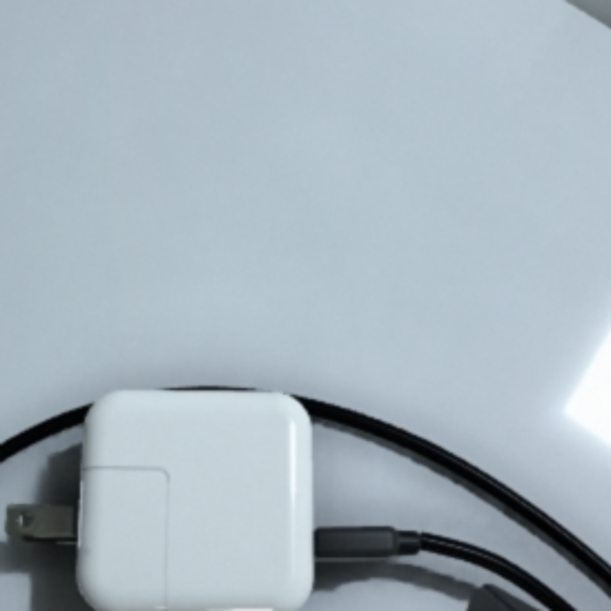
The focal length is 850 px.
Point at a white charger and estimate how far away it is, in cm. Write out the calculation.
Location: (239, 498)
Edges: (7, 505), (312, 505)
Span in pixels = 312 - 7 = 305 px
True span ≈ 6.1 cm
Depth = focal length * true span / span in pixels = 850 * 6.1 / 305 = 17.0 cm
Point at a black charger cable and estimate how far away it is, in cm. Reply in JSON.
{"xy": [482, 482], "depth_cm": 18.4}
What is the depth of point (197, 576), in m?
0.154
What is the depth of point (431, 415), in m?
0.193
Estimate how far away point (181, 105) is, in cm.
21.9
